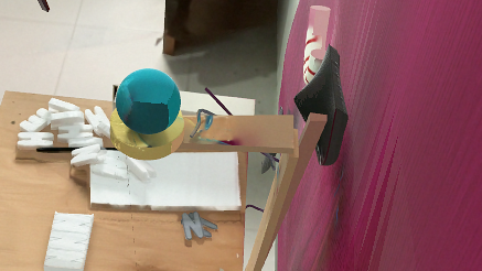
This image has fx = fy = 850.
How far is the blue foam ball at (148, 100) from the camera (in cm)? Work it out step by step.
Physical span ≈ 8.3 cm
Endpoints: (148, 68), (148, 134)
Apparent span = 134 - 68 = 66 px
Depth = focal length * physical span / apparent span = 850 * 8.3 / 66 = 106.9 cm
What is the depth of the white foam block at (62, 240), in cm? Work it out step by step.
Physical span ≈ 6.6 cm
Endpoints: (49, 238), (87, 246)
Apparent span = sqrt((87 - 49)^2 + (246 - 238)^2) = 39 px
Depth = focal length * physical span / apparent span = 850 * 6.6 / 39 = 143.8 cm
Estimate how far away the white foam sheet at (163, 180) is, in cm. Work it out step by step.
Physical span ≈ 26.6 cm
Endpoints: (90, 179), (239, 182)
Apparent span = sqrt((239 - 90)^2 + (182 - 179)^2) = 149 px
Depth = focal length * physical span / apparent span = 850 * 26.6 / 149 = 151.7 cm
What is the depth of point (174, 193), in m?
1.499
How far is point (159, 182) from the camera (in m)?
1.514
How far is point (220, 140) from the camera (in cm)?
112.8
